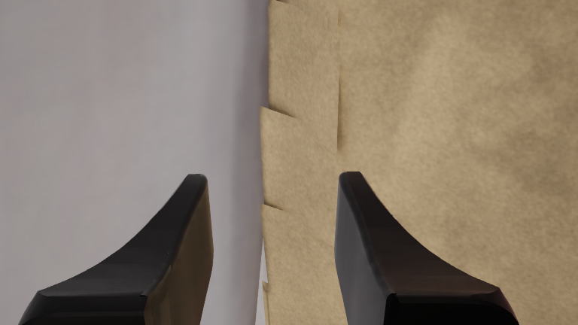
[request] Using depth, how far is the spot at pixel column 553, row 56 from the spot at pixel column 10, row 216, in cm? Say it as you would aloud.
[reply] thirty centimetres
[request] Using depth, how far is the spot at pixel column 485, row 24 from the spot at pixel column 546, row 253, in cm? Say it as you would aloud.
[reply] thirteen centimetres
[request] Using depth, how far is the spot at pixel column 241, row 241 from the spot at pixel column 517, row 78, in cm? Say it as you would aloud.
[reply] thirty-five centimetres
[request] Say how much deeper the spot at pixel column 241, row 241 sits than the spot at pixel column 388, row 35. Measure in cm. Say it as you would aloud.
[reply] twenty-six centimetres
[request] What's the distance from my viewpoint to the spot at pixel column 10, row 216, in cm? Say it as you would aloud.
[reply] thirty-nine centimetres
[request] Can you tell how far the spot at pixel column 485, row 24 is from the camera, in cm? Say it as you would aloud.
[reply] thirty-five centimetres
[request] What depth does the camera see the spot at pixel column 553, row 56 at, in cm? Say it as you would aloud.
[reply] thirty-three centimetres
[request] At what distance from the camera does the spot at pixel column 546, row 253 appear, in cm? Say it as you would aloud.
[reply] thirty-eight centimetres
